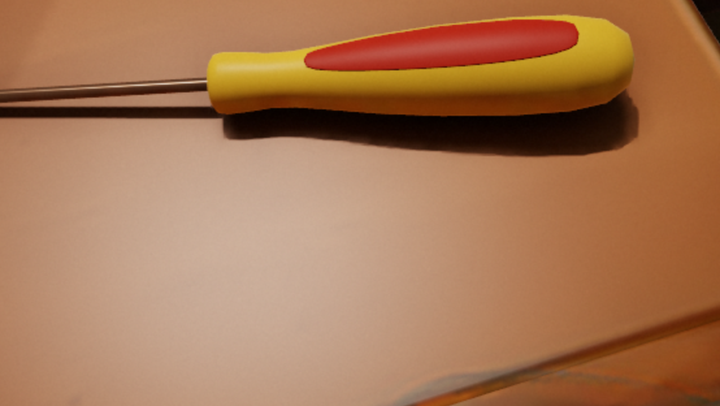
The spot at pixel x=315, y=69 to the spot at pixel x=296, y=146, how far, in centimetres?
1.6
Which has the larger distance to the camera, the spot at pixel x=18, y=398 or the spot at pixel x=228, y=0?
spot at pixel x=228, y=0
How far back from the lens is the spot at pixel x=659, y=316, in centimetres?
15.2
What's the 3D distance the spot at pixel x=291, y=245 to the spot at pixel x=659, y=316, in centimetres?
6.6
